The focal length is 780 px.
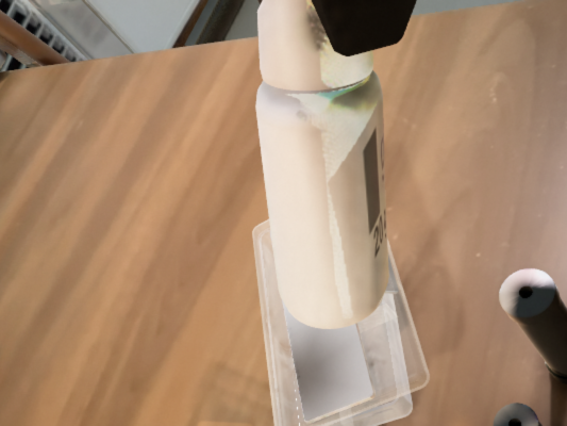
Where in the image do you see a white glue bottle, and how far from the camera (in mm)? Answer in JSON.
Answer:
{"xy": [333, 191], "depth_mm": 159}

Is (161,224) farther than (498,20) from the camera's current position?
Yes

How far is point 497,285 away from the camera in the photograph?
1.195 feet

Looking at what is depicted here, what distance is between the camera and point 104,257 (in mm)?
544

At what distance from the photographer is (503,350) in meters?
0.344

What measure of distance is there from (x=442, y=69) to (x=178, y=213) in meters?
0.196

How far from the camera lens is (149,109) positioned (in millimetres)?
624

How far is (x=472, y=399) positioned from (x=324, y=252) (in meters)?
0.202

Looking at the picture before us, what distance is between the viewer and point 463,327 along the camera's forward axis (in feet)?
1.186

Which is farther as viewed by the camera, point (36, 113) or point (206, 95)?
point (36, 113)

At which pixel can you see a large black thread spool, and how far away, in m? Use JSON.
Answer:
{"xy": [521, 297], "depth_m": 0.283}

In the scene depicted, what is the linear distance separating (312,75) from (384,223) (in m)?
0.041

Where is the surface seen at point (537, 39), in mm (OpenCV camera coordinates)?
(143, -98, 439)

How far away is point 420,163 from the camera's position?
434mm

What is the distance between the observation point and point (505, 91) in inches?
16.94

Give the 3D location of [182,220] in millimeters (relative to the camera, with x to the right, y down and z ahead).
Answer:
(-67, 5, 520)

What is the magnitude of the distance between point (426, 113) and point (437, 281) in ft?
0.380

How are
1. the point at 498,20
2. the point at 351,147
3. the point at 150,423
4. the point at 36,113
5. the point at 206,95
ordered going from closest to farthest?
the point at 351,147 < the point at 150,423 < the point at 498,20 < the point at 206,95 < the point at 36,113

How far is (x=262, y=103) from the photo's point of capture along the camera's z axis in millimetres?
160
